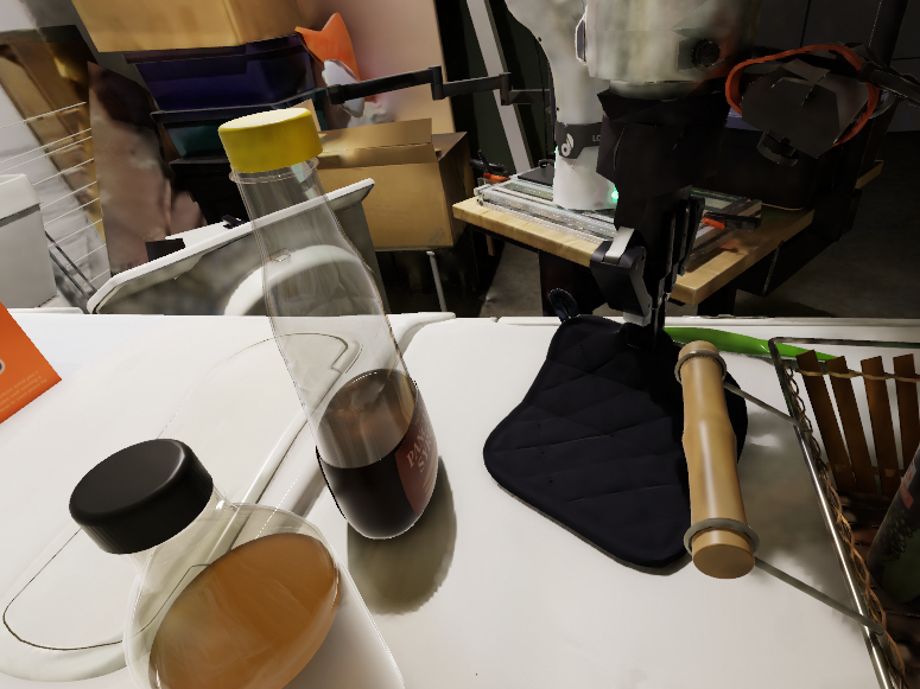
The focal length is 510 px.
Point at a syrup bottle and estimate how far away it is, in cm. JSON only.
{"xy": [305, 308], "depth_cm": 24.1}
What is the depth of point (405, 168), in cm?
174.9
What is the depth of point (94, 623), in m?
0.284
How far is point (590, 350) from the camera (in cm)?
41.3
